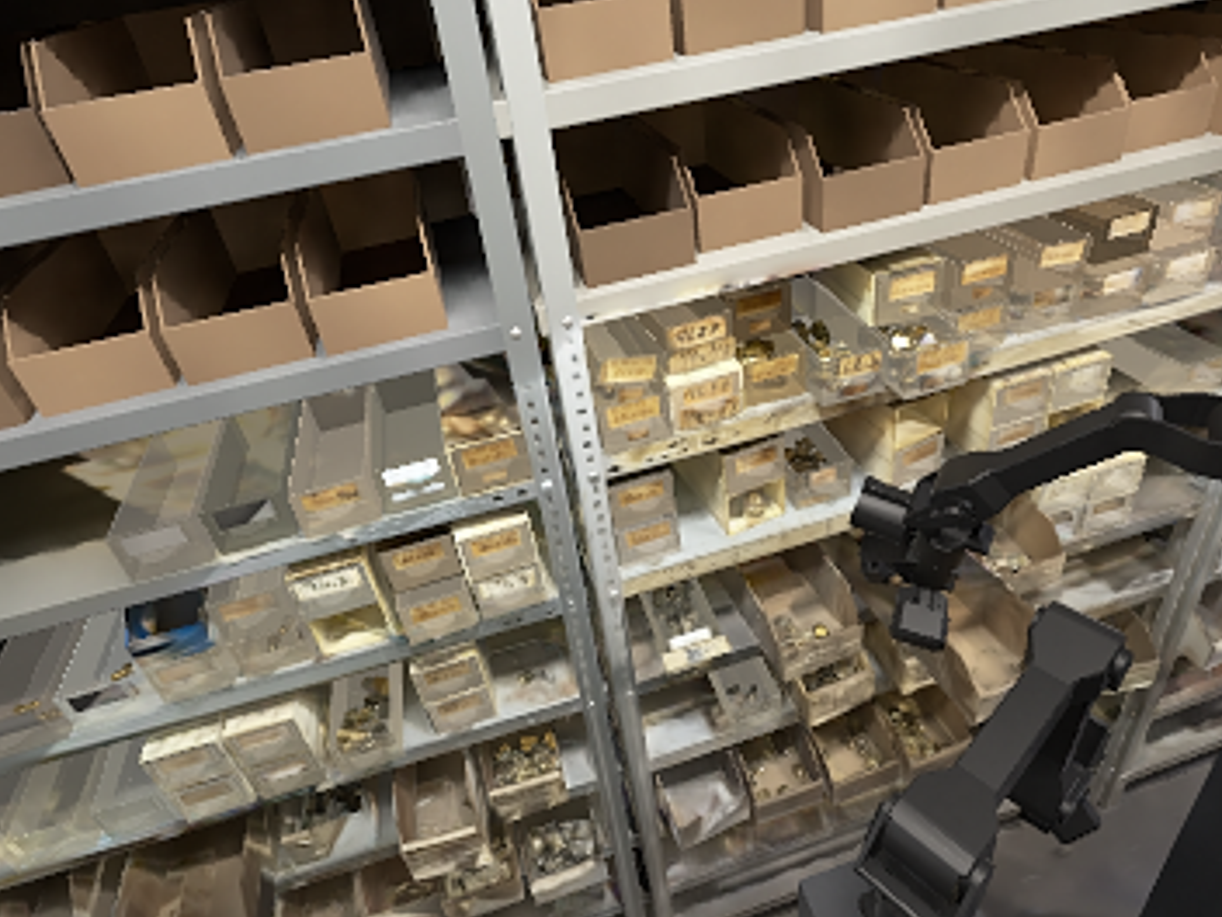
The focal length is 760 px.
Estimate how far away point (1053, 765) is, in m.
0.836
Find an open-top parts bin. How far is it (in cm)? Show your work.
Location: (765, 599)
Edge pixels: (749, 627), (850, 585)
Span in the image = sqrt((850 - 749)**2 + (627 - 585)**2) = 109 px
Actual span ~ 15.9 cm
Depth = focal length * actual span / span in the image = 760 * 15.9 / 109 = 110.9 cm
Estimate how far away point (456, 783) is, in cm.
122.6
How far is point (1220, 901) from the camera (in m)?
0.882
